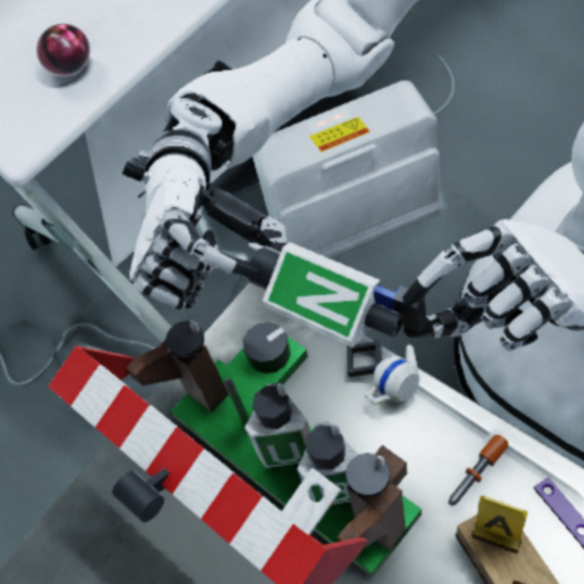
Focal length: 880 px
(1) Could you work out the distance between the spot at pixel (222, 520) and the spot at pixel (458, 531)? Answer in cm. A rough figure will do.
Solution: About 24 cm apart.
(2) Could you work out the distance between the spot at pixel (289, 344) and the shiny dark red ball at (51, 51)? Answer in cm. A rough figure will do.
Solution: About 56 cm apart.
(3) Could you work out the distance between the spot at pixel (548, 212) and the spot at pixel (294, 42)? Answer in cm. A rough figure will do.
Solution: About 67 cm apart.
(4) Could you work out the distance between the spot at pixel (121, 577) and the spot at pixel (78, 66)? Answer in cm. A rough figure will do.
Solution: About 69 cm apart.
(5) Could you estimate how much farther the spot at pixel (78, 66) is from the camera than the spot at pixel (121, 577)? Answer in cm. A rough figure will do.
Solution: That's about 39 cm.
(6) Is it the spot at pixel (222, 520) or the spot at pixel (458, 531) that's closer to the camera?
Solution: That's the spot at pixel (222, 520).
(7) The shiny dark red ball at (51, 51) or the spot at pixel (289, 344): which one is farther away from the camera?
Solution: The shiny dark red ball at (51, 51).
